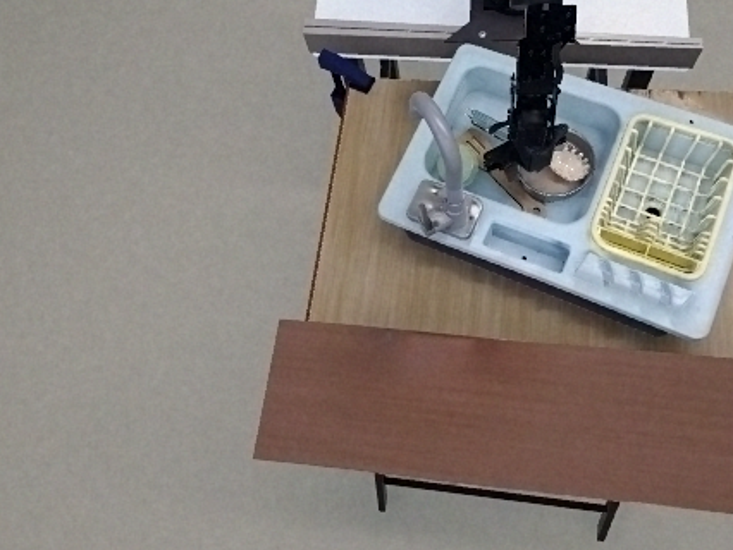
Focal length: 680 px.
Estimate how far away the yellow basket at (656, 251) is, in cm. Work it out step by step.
Actual size ~ 13.4 cm
Opposite edges: (607, 177), (724, 215)
Apparent size = sqrt((724 - 607)**2 + (215 - 177)**2) = 123 px
Depth = focal length * actual size / apparent size = 680 * 13.4 / 123 = 74.1 cm
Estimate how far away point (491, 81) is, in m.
0.893
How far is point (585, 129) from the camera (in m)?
0.887
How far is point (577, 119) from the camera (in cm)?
88.1
